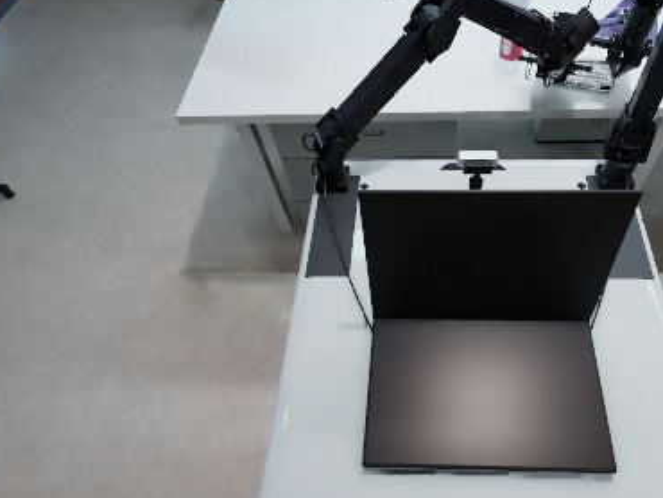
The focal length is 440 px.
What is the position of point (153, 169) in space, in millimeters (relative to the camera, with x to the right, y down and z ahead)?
(-808, -330, 2420)

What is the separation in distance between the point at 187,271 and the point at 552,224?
1645mm

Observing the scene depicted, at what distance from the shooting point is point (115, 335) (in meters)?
1.826

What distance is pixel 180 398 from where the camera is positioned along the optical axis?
159.6 centimetres

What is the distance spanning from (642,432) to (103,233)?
2.203m

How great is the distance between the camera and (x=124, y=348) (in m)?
1.781

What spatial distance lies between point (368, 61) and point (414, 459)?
107.7cm

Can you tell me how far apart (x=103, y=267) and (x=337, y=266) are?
4.989ft

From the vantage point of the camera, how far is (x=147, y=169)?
7.961ft

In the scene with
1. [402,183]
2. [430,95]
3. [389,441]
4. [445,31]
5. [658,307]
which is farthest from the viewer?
[430,95]

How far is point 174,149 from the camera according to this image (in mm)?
2489

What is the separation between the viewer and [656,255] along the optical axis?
1.570m

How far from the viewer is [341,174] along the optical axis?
0.984 meters

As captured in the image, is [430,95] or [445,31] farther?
[430,95]

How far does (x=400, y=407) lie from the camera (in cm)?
65.0

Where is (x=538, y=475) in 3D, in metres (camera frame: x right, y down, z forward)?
(0.312, 0.340, 0.558)

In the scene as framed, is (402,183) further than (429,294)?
Yes

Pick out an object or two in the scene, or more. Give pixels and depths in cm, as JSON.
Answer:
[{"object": "laptop", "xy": [472, 317], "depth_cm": 72.0}]
